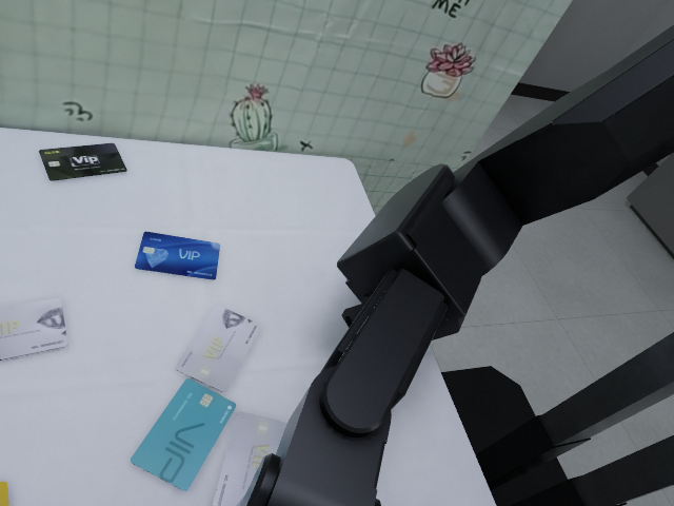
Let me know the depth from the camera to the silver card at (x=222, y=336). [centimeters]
50.0 centimeters
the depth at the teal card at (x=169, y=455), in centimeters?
41.3 centimeters
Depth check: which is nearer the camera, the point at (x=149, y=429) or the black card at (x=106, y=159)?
The point at (x=149, y=429)
